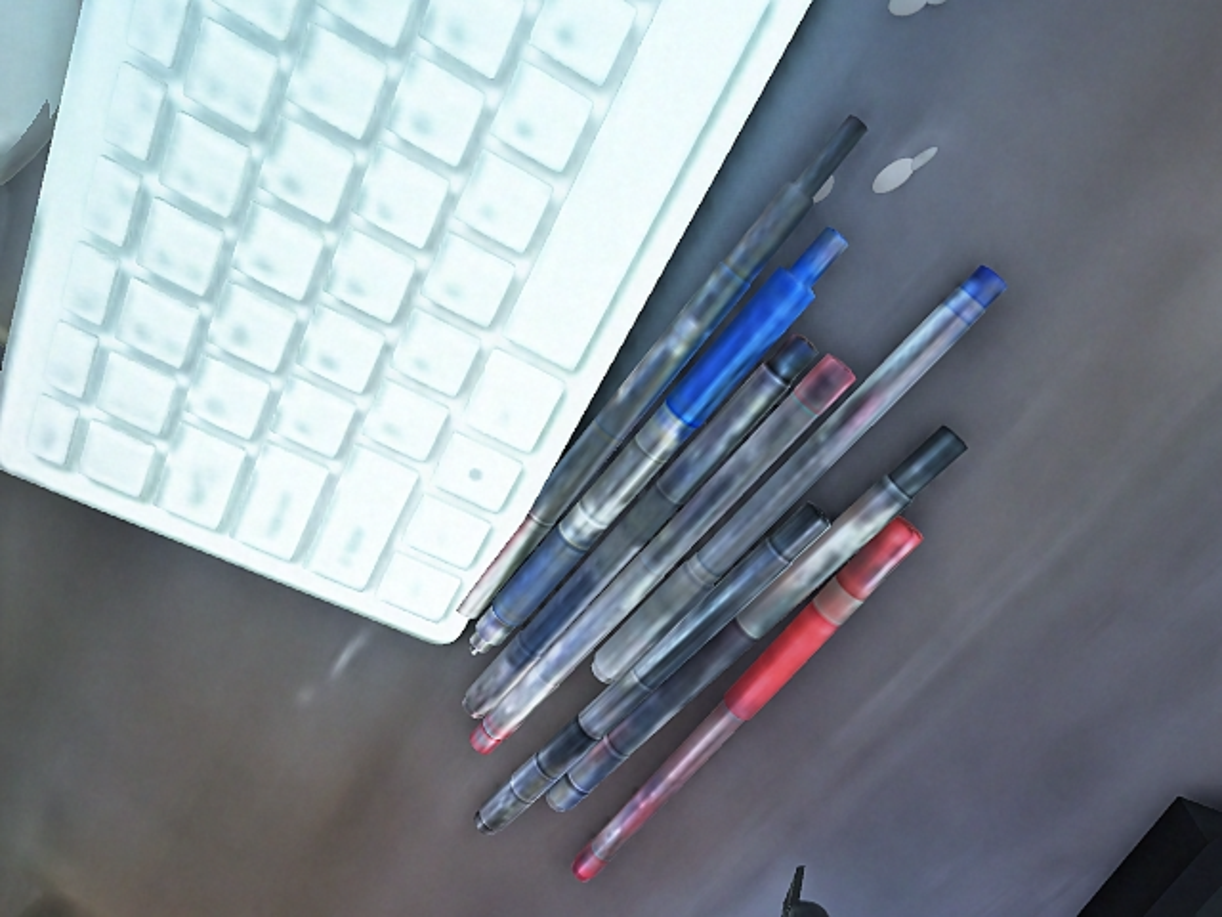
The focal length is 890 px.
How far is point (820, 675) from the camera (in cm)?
24.3
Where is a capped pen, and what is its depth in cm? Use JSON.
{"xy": [816, 522], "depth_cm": 21.7}
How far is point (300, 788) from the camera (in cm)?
28.1
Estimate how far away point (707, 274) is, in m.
0.205
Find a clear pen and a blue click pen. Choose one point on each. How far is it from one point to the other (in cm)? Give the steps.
Clear pen: at (701, 583), depth ≈ 22.6 cm
Blue click pen: at (776, 316), depth ≈ 19.7 cm
Gap across the image ≈ 6.5 cm
Depth gap = 22.6 - 19.7 = 2.9 cm
Straight-line distance = √(gap across the image² + depth gap²) = √(6.5² + 2.9²) = 7.1 cm
